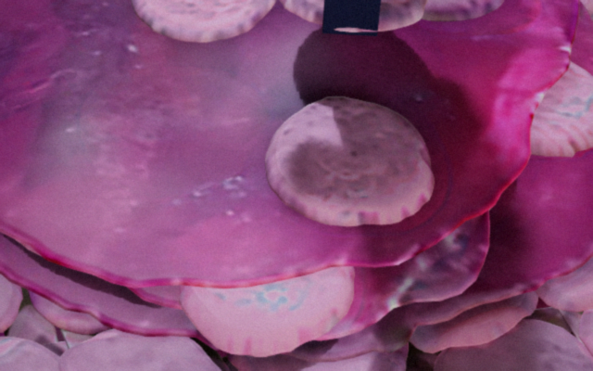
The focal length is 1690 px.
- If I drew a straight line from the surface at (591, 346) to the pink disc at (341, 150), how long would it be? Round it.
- Roughly 15 cm.
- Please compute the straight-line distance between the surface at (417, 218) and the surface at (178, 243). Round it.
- It comes to 11 cm.
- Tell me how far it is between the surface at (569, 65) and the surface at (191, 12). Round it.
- About 20 cm.
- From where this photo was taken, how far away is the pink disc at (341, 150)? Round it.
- 80 cm or so.
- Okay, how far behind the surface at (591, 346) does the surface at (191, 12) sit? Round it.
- It's 13 cm deeper.
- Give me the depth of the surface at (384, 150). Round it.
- The camera is 80 cm from the surface at (384, 150).
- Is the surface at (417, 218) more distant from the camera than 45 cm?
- yes
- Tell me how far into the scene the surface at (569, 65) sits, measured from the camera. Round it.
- Somewhere near 88 cm.
